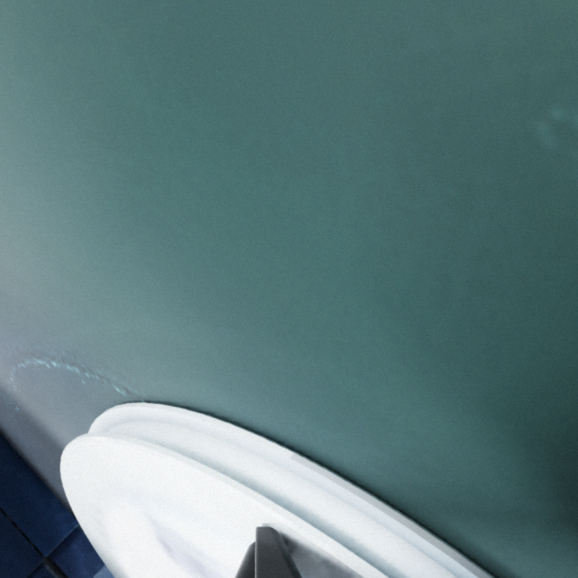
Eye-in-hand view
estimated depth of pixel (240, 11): 6.4 centimeters
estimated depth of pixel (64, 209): 11.0 centimeters
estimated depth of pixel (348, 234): 7.3 centimeters
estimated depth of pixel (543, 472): 7.6 centimeters
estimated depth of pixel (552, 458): 7.4 centimeters
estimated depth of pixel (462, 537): 9.5 centimeters
